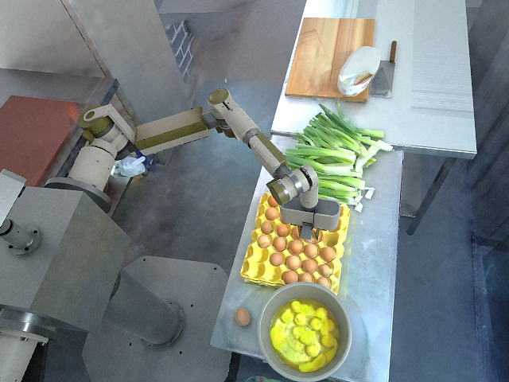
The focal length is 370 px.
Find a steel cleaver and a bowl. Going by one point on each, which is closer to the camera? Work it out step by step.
Steel cleaver: pixel (382, 91), depth: about 148.9 cm
Bowl: pixel (299, 325), depth: about 104.1 cm
Compare the depths: 104.1 < 148.9
Closer: bowl
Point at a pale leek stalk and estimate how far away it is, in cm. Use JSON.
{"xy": [372, 152], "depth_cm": 129.0}
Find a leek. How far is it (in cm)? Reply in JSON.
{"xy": [344, 126], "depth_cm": 135.0}
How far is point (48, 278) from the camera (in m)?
0.753
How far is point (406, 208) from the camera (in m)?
1.850
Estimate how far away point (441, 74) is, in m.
1.501
